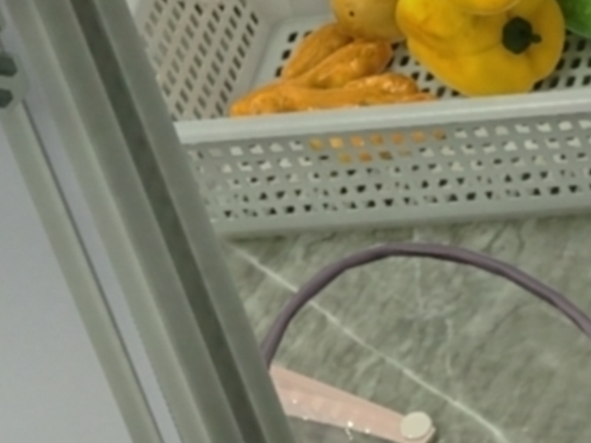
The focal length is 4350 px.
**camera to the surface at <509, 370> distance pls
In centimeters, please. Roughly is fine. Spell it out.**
Two hundred twenty-four centimetres.

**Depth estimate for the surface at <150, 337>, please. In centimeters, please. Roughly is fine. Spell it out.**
One hundred twelve centimetres.

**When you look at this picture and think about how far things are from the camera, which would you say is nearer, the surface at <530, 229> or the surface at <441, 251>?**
The surface at <441, 251>.

